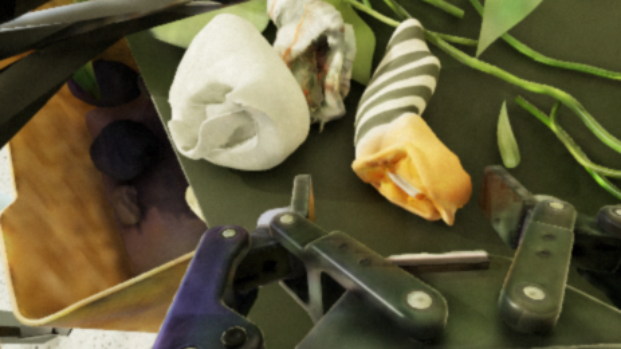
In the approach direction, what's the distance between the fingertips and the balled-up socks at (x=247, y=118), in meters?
about 0.022 meters

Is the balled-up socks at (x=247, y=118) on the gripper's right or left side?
left

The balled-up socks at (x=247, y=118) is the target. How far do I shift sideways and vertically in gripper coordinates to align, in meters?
left: 0.072 meters and up: 0.025 meters

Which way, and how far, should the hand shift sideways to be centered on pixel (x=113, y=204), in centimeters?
left: 27.0 centimeters

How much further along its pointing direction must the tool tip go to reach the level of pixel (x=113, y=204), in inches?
about 7.7 inches

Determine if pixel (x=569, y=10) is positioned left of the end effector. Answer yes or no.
no

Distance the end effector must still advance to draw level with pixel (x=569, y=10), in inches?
about 4.9 inches

